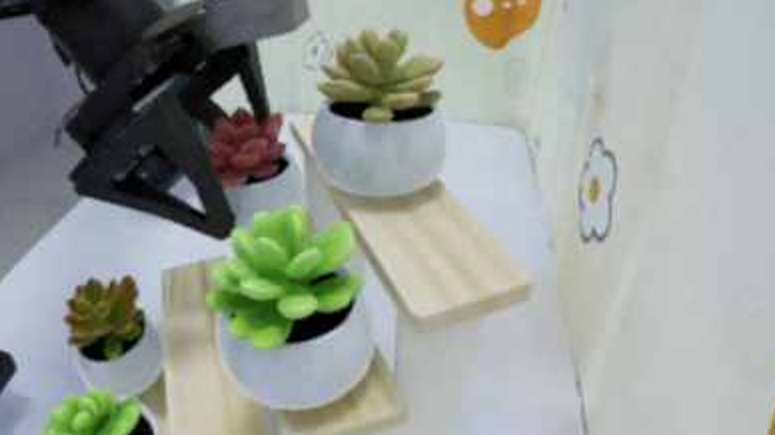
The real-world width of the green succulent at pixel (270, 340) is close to 2.3 inches.
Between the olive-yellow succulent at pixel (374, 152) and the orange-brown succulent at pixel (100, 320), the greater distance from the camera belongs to the orange-brown succulent.
